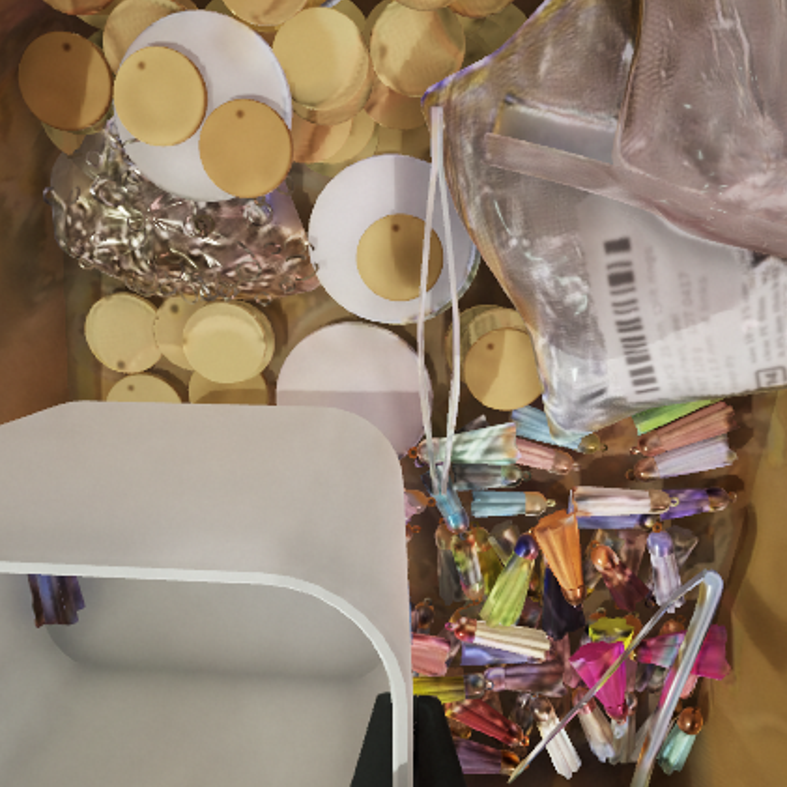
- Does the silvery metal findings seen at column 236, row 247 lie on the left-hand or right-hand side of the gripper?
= left
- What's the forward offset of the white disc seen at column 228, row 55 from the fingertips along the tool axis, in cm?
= 16.4
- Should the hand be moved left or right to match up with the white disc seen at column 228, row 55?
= left
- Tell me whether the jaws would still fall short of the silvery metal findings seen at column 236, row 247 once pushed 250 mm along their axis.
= no
